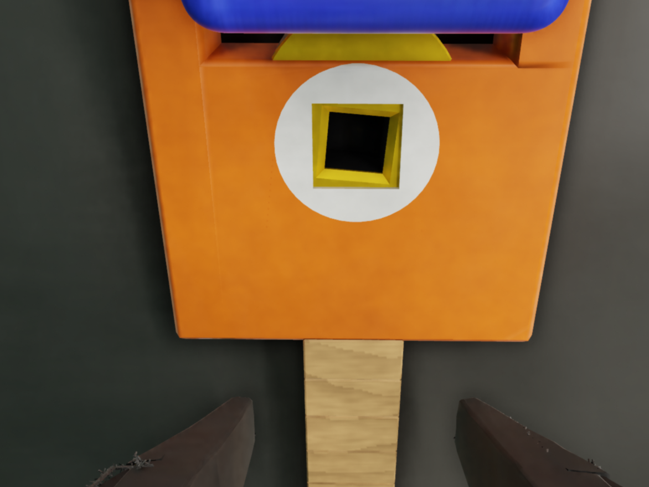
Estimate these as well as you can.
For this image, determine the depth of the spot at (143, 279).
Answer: ~124 mm
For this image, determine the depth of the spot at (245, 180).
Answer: ~98 mm
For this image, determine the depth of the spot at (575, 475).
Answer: ~86 mm
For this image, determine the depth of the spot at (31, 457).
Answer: ~148 mm
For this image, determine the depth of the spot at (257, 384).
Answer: ~136 mm
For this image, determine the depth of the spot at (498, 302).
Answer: ~107 mm
